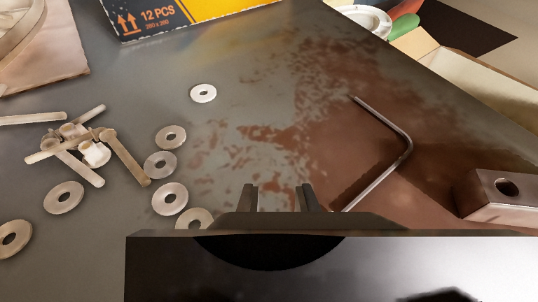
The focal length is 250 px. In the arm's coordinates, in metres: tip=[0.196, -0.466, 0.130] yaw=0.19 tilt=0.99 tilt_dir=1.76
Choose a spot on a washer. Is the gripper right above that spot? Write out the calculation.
Washer: pixel (51, 202)
Spot straight below the gripper: (274, 242)
Offset right in the image: about -0.178 m
Offset up in the image: about 0.030 m
Image right, in the arm's axes = (cos(yaw), sin(yaw)) = (cos(0.19), sin(0.19)) = (0.982, 0.189)
Image up, in the arm's axes = (-sin(yaw), cos(yaw)) = (-0.189, 0.982)
Move = offset right * image right + offset up * image up = -0.178 * (0.982, 0.189) + 0.030 * (-0.189, 0.982) = (-0.180, -0.004) m
New position = tip + move = (0.196, -0.466) + (-0.180, -0.004) = (0.016, -0.470) m
Length of the move = sqrt((-0.180)^2 + (-0.004)^2) = 0.180 m
Lined up (within 0.02 m)? 0.180 >= 0.02, so no
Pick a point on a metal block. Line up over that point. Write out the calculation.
Metal block: pixel (488, 199)
Spot straight below the gripper: (274, 242)
Offset right in the image: about 0.148 m
Offset up in the image: about 0.021 m
Image right, in the arm's axes = (cos(yaw), sin(yaw)) = (cos(0.19), sin(0.19)) = (0.982, 0.189)
Image up, in the arm's axes = (-sin(yaw), cos(yaw)) = (-0.189, 0.982)
Move = offset right * image right + offset up * image up = 0.148 * (0.982, 0.189) + 0.021 * (-0.189, 0.982) = (0.141, 0.049) m
New position = tip + move = (0.196, -0.466) + (0.141, 0.049) = (0.337, -0.417) m
Length of the move = sqrt(0.141^2 + 0.049^2) = 0.149 m
Lined up already (within 0.02 m)? 0.149 >= 0.02, so no
